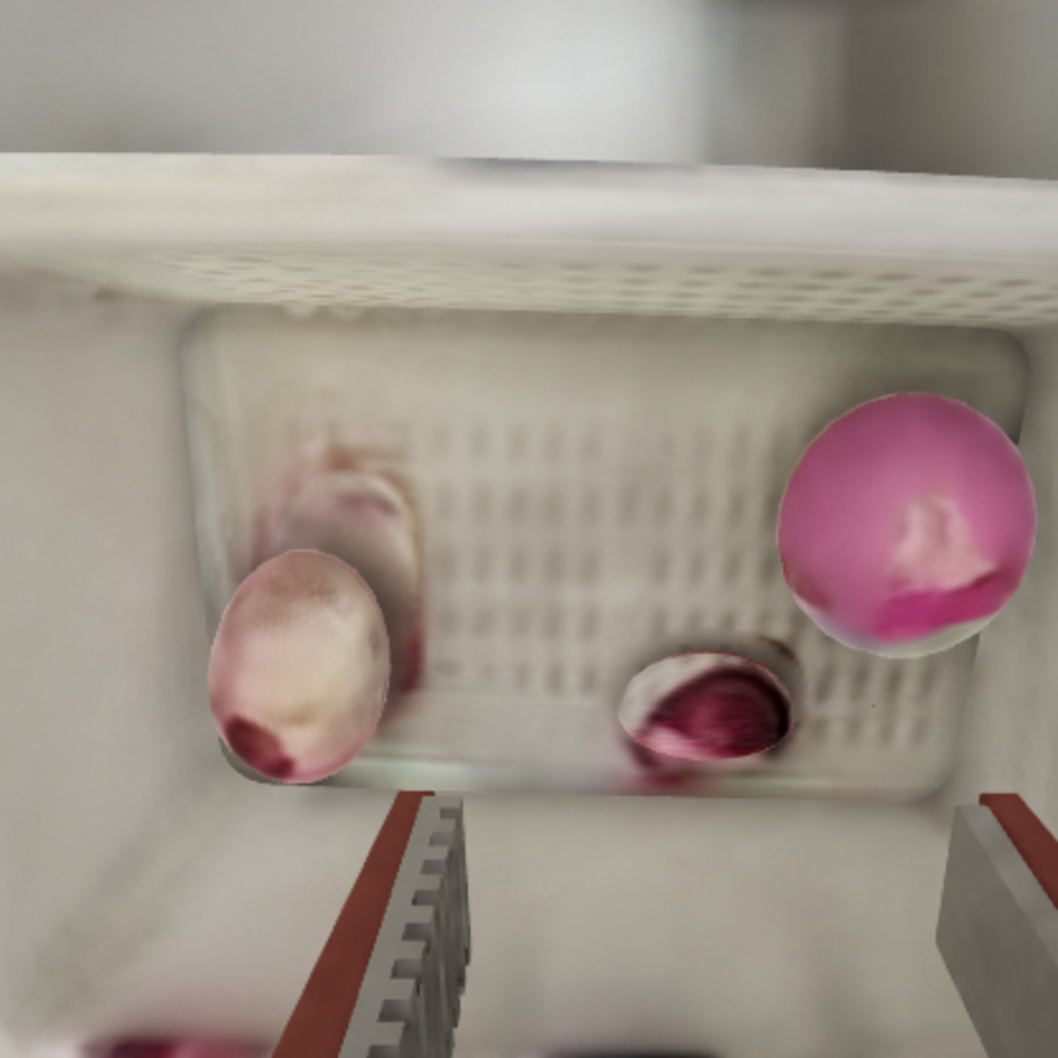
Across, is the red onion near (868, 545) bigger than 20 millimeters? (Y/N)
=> Y
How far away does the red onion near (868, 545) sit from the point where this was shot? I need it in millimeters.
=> 157 millimeters
